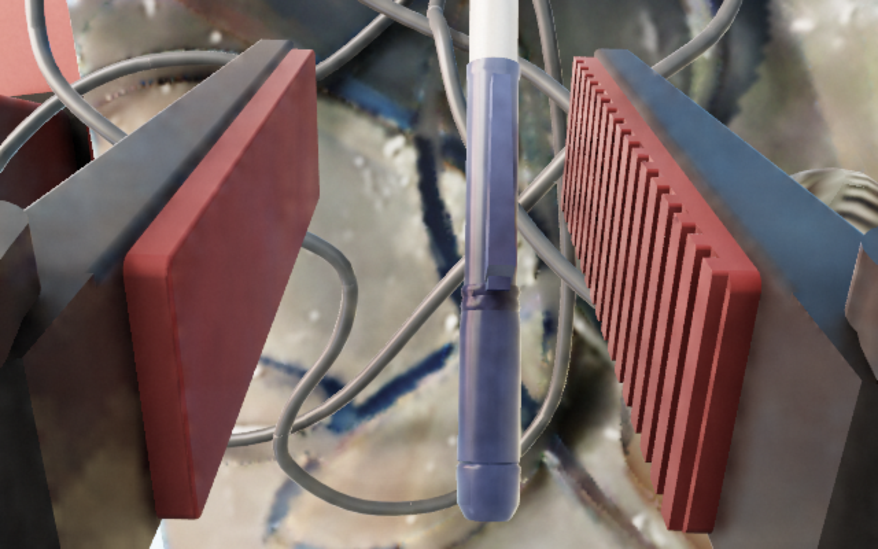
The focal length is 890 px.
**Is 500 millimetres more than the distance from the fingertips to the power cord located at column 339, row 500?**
Yes.

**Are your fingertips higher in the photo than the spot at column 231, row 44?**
No.

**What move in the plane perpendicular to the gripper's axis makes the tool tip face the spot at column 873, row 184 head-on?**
122 millimetres right and 49 millimetres down.

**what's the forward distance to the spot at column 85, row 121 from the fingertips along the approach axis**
133 millimetres.

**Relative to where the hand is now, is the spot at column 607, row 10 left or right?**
Right.

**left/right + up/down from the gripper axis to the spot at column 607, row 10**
57 millimetres right and 14 millimetres down.

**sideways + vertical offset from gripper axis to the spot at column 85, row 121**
104 millimetres left and 35 millimetres down.

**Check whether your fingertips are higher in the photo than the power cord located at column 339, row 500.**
Yes.

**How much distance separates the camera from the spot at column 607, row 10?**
312 millimetres.

